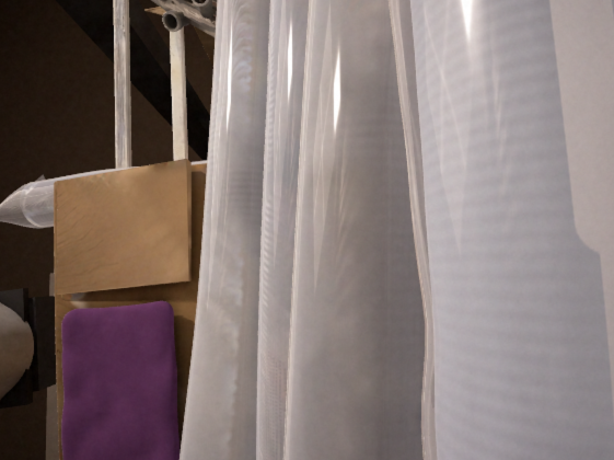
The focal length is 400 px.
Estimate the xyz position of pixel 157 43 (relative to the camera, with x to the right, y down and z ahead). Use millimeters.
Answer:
(-530, -661, 1407)

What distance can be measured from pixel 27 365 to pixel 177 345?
0.398 meters

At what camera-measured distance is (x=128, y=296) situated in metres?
0.361

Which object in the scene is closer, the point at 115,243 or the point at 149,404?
the point at 149,404

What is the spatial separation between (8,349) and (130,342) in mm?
362

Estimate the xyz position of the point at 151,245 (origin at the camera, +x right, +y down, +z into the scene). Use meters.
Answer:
(-0.138, 0.014, 0.356)

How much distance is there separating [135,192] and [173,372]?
16.1cm

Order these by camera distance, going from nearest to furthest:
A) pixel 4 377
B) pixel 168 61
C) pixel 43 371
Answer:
pixel 4 377 → pixel 43 371 → pixel 168 61

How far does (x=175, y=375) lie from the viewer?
341 millimetres

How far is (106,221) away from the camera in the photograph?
1.182 feet

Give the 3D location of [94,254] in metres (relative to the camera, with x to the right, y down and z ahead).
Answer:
(-0.190, 0.022, 0.358)

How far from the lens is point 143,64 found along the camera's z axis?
4.536 feet

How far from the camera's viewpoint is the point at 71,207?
1.195 feet

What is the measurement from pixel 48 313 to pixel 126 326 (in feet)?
1.337

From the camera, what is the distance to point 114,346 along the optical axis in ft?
1.119

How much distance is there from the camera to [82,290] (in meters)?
0.356

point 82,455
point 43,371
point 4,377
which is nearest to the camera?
point 82,455

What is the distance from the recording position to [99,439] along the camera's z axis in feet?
1.088

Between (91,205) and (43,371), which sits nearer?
(91,205)

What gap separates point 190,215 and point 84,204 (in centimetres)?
9.7

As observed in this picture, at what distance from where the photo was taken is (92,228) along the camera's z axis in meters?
0.361

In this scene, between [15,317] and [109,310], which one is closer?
[109,310]

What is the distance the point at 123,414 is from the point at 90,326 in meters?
0.078
